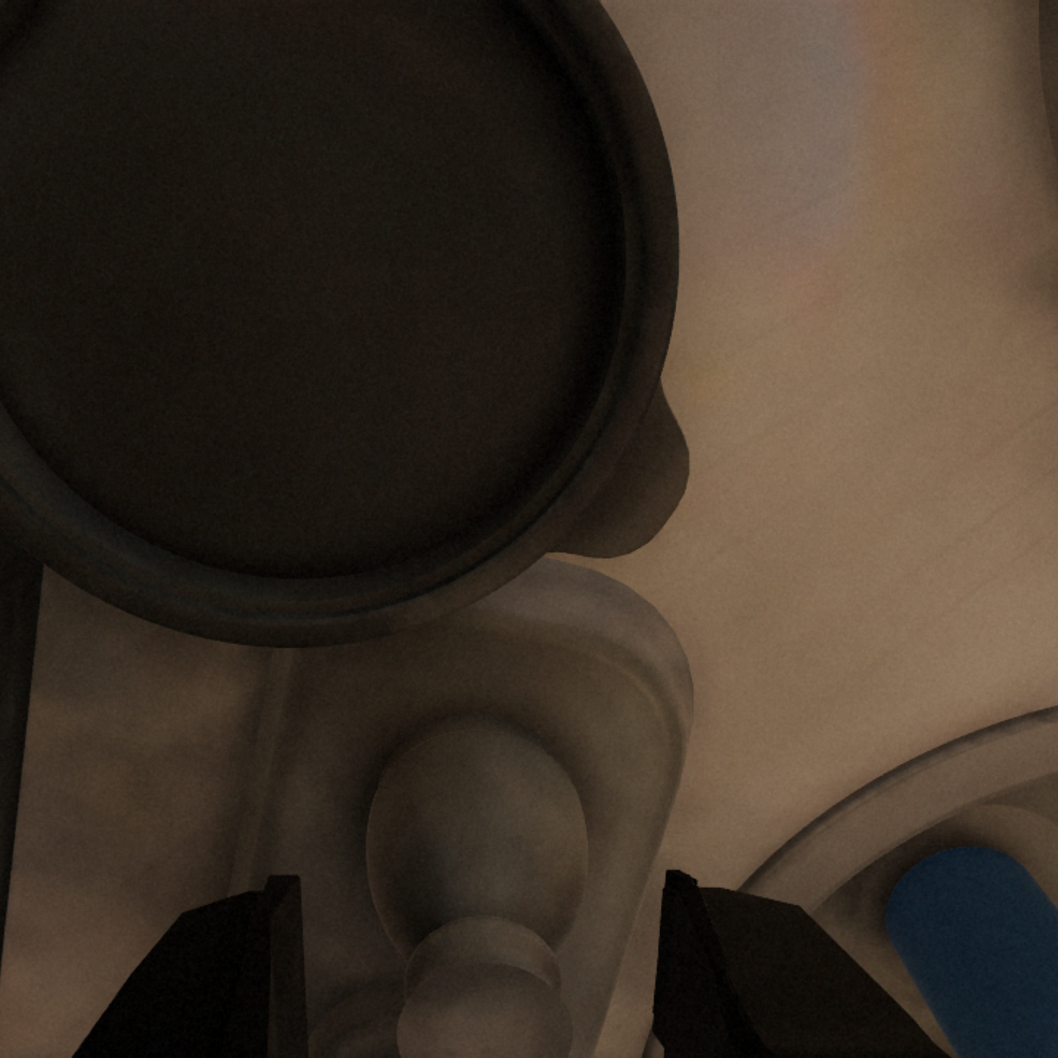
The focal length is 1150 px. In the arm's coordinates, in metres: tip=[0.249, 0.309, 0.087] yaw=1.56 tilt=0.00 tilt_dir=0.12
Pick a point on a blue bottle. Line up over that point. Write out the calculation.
Blue bottle: pixel (1011, 980)
Going straight down, the gripper lands at: (476, 803)
Error right in the image ≈ 0.097 m
Error up in the image ≈ -0.057 m
Image right, in the arm's axes = (cos(yaw), sin(yaw)) = (cos(1.56), sin(1.56)) = (0.011, 1.000)
Image up, in the arm's axes = (-sin(yaw), cos(yaw)) = (-1.000, 0.011)
Move = error right · image right + error up · image up = 0.097 · (0.011, 1.000) + (-0.057) · (-1.000, 0.011) = (0.058, 0.096) m
Goal = tip + move = (0.249, 0.309) + (0.058, 0.096) = (0.307, 0.405) m
Distance to move = √(0.058² + 0.096²) = 0.112 m
Lined up already (within 0.02 m)? 0.112 ≥ 0.02, so no
